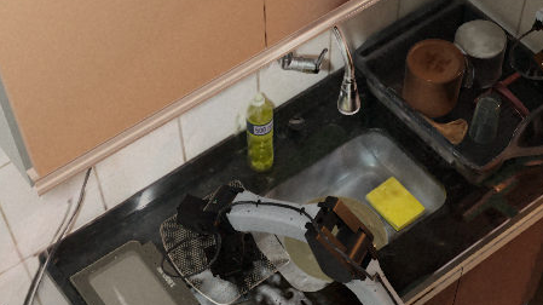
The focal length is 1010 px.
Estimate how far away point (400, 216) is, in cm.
232.5
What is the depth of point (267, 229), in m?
1.806
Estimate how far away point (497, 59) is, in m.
2.314
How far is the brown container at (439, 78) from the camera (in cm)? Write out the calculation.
Real size ≈ 12.7 cm
Opposite edges: (405, 70), (460, 84)
Size in the image = √((460 − 405)² + (84 − 70)²) = 57 px
Depth = focal length × real size ÷ size in the image = 1010 × 12.7 ÷ 57 = 225.0 cm
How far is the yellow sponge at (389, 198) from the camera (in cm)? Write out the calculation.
Real size ≈ 12.2 cm
Opposite edges: (377, 186), (413, 222)
Size in the image = √((413 − 377)² + (222 − 186)²) = 51 px
Depth = focal length × real size ÷ size in the image = 1010 × 12.2 ÷ 51 = 241.6 cm
